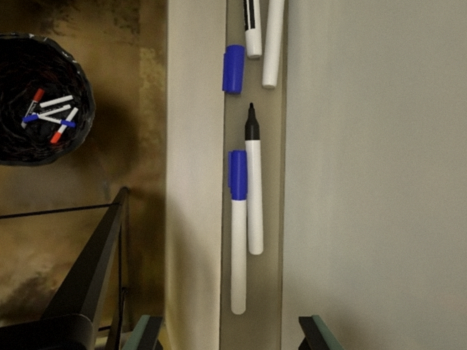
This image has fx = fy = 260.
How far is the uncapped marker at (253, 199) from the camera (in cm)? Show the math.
Actual size ≈ 12.7 cm
Endpoints: (251, 102), (255, 254)
Size in the image = √((255 - 251)² + (254 - 102)²) = 152 px
Depth = focal length × actual size / size in the image = 260 × 12.7 / 152 = 21.7 cm
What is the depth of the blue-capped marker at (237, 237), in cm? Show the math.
Actual size ≈ 13.6 cm
Endpoints: (237, 150), (237, 314)
Size in the image = 314 - 150 = 164 px
Depth = focal length × actual size / size in the image = 260 × 13.6 / 164 = 21.6 cm
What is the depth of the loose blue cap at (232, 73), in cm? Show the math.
Actual size ≈ 3.8 cm
Endpoints: (232, 94), (234, 44)
Size in the image = √((234 - 232)² + (94 - 44)²) = 50 px
Depth = focal length × actual size / size in the image = 260 × 3.8 / 50 = 19.8 cm
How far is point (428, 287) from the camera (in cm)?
12.4
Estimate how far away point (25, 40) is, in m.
0.599
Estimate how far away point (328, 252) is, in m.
0.185
